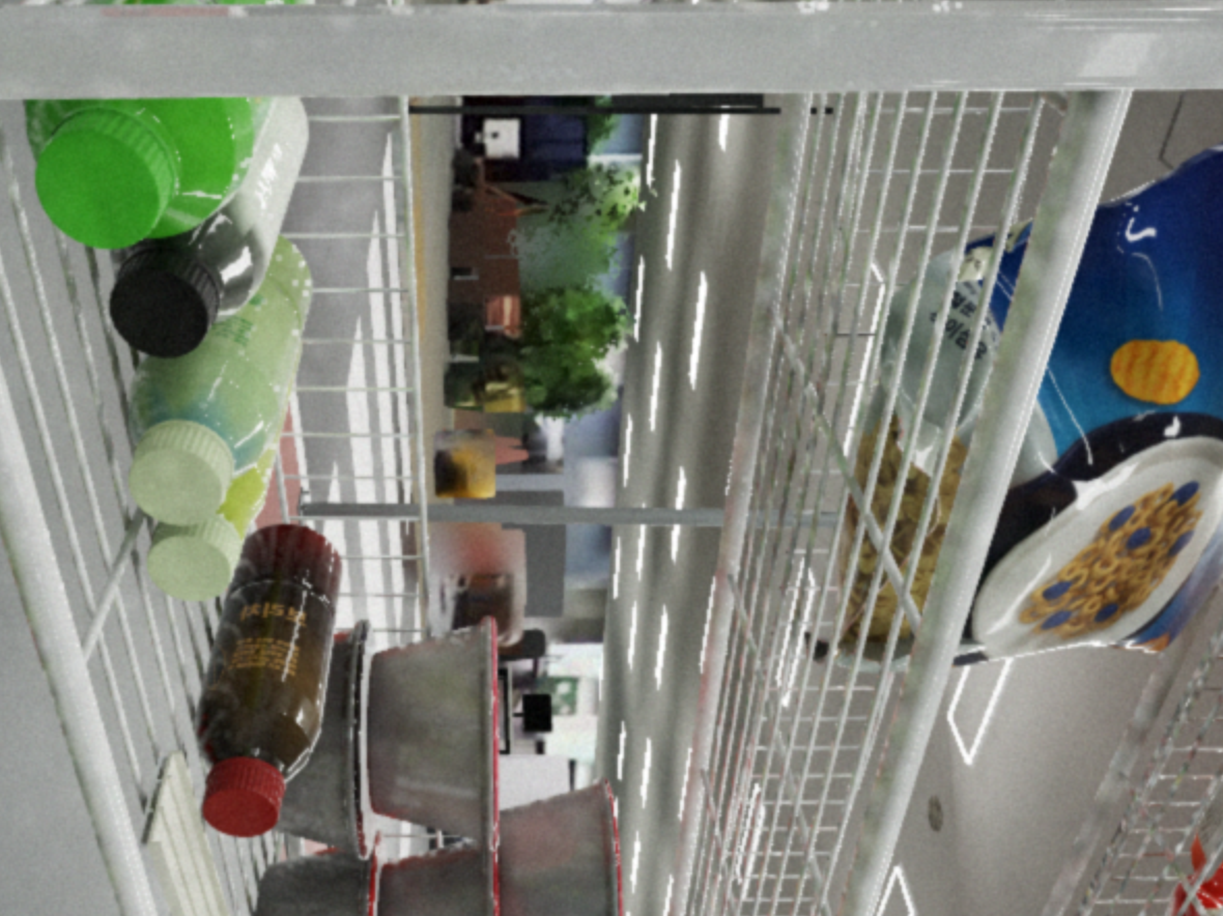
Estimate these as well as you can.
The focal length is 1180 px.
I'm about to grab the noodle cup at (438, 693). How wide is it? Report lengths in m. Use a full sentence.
The estimated width of the noodle cup at (438, 693) is 0.067 meters.
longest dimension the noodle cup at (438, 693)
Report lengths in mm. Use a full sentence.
Measured along its longest side, the noodle cup at (438, 693) is about 98 millimeters.
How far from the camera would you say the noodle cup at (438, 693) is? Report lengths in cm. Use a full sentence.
Seen from the camera, the noodle cup at (438, 693) lies at a depth of 58.5 centimeters.
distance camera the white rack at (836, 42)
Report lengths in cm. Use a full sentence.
The white rack at (836, 42) appears at a camera distance of 24.8 centimeters.
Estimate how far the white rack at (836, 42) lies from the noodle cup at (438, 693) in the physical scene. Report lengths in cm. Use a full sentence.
distance from the noodle cup at (438, 693) to the white rack at (836, 42) is roughly 39.2 centimeters
